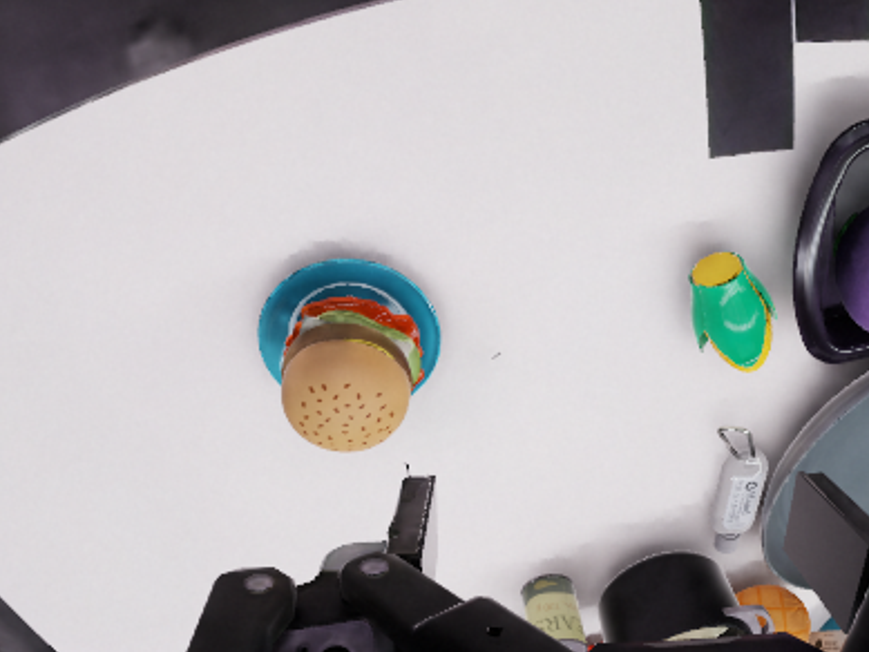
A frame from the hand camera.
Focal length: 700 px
From the end effector fingertips to the toy hamburger seen at (338,358) it is 17.8 cm.
The left-right offset of the spot at (197,313) with respect to the end effector is 18.7 cm to the left.
Seen from the wrist camera, the spot at (197,313) sits off the gripper axis vertically, at 0.6 cm up.
The axial distance from the jaws to the spot at (197,313) is 19.9 cm.
